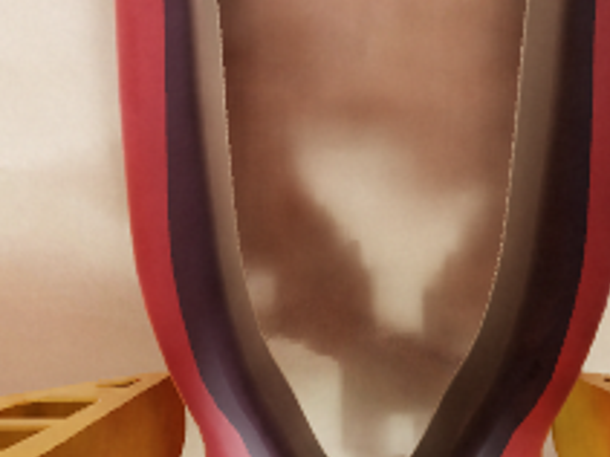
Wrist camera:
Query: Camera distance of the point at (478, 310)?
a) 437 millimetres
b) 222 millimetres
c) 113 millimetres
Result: c
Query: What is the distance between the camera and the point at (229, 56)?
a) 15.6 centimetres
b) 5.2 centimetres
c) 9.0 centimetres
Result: c
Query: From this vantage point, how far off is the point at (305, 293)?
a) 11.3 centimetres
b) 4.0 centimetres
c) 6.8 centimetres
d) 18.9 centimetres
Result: a
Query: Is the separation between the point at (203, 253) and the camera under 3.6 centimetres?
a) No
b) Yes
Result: a
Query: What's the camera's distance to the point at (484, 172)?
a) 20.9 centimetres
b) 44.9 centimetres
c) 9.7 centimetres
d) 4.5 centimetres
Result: c
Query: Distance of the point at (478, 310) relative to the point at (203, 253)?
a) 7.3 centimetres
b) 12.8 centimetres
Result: a
